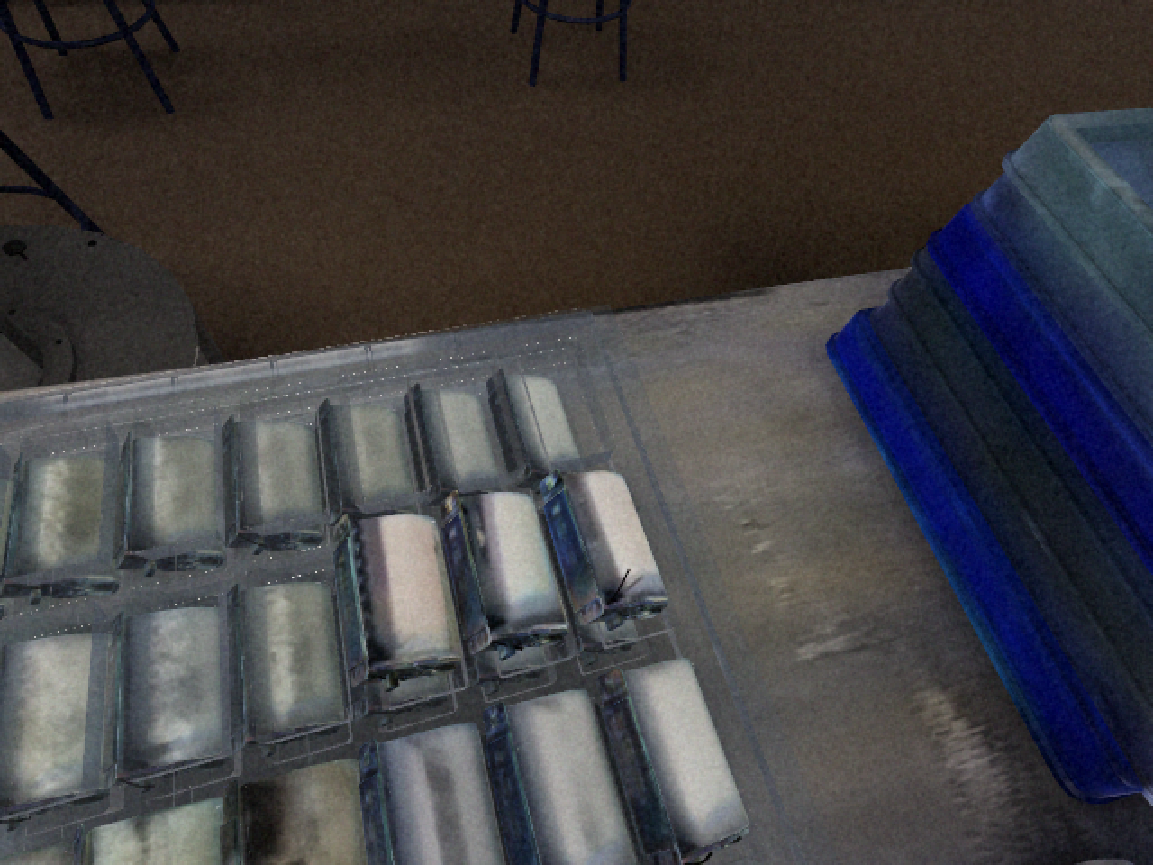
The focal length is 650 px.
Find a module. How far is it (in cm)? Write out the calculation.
Position in the image: (571, 799)
Opposite edges: (495, 797), (610, 774)
Span in the image = sqrt((610 - 495)^2 + (797 - 774)^2) = 117 px
Actual span ≈ 4.7 cm
Depth = focal length * actual span / span in the image = 650 * 4.7 / 117 = 26.1 cm
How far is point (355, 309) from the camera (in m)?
1.376
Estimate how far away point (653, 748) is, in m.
0.258
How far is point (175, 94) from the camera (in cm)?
166.7
